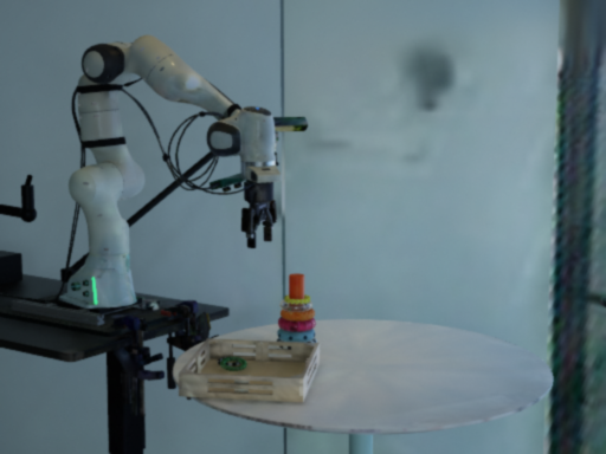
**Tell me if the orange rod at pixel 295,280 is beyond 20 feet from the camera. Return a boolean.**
False

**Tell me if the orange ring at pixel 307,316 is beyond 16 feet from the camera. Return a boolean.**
False

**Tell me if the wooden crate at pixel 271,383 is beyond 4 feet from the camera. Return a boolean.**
True

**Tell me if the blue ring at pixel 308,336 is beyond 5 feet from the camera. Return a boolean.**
True

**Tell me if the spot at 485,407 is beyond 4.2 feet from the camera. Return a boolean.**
True

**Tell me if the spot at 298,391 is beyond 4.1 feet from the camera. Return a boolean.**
True

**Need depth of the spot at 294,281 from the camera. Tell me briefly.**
It's about 9.7 feet away.

